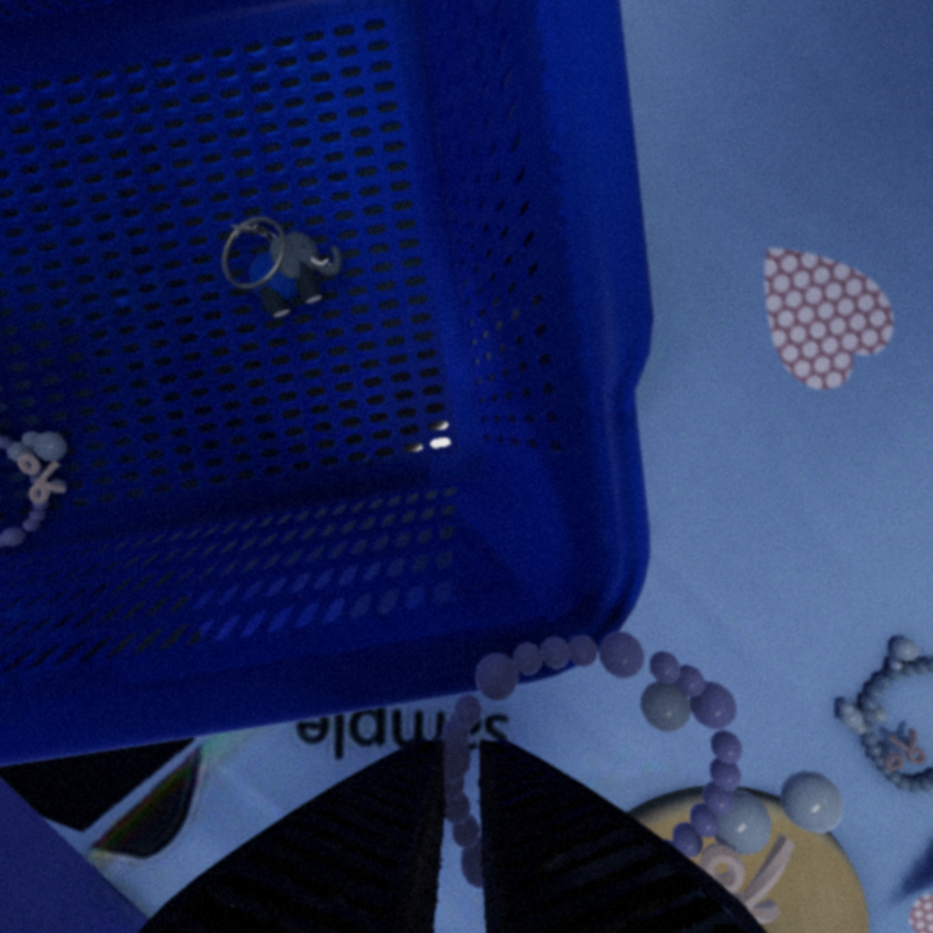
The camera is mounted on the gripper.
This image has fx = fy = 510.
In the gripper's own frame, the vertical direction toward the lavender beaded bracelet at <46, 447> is up.
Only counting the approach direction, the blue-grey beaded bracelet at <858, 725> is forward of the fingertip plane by 12.4 cm.
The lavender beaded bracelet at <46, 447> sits 20.5 cm from the camera.
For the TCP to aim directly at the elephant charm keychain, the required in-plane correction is 7.5 cm to the left and 11.7 cm up.
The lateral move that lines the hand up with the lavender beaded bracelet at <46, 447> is 17.0 cm to the left.
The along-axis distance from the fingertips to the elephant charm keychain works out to 10.4 cm.
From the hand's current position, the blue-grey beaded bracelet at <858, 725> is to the right.
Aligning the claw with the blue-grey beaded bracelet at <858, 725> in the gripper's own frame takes 17.2 cm to the right and 7.2 cm down.
